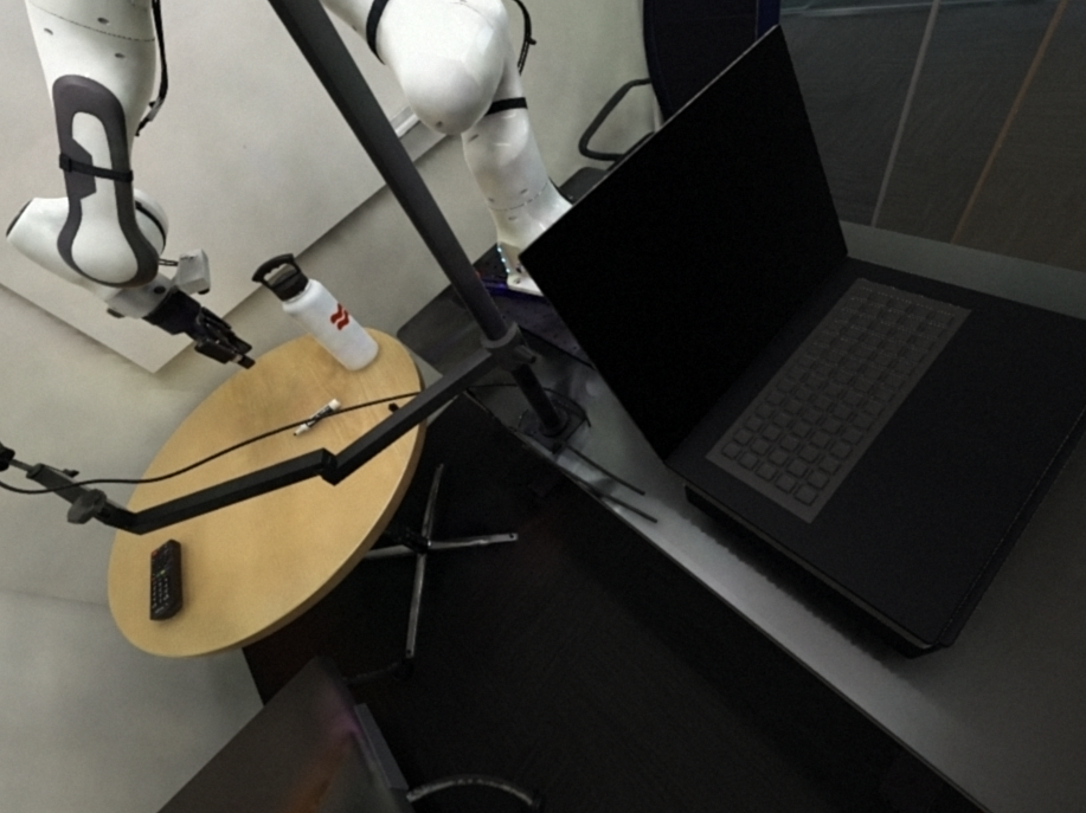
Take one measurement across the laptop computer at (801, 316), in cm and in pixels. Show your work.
Physical size: about 43.1 cm
Edge pixels: (624, 160), (1020, 510)
Size in pixels = sqrt((1020 - 624)^2 + (510 - 160)^2) = 529 px
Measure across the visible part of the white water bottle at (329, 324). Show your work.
Physical size: about 21.4 cm
Edge pixels: (298, 293), (369, 364)
Size in pixels = sqrt((369 - 298)^2 + (364 - 293)^2) = 100 px
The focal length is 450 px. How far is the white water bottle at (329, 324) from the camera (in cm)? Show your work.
Distance from the camera = focal length * physical size / size in pixels = 450 * 21.4 / 100 = 96.3 cm
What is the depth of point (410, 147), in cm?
127.6
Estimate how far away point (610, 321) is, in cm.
40.2
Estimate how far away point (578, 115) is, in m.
1.68
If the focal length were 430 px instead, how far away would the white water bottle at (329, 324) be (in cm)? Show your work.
Distance from the camera = focal length * physical size / size in pixels = 430 * 21.4 / 100 = 92.0 cm
